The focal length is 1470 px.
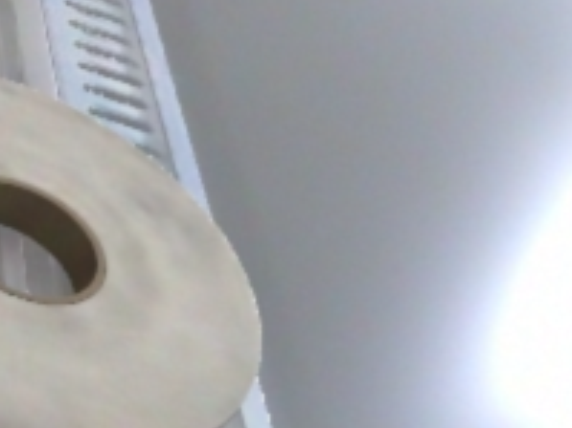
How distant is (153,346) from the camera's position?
1.062 feet

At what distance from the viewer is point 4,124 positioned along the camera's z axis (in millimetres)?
357

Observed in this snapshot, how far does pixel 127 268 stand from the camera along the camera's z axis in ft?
1.116

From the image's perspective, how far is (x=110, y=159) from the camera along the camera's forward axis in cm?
37.0

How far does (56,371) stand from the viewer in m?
0.301

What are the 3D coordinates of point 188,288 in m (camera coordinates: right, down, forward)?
(-0.023, 0.018, 0.347)

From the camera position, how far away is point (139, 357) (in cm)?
31.8

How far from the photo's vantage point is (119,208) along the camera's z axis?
1.169ft

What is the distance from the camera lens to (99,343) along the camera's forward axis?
315 mm

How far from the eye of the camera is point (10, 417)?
28.4 centimetres
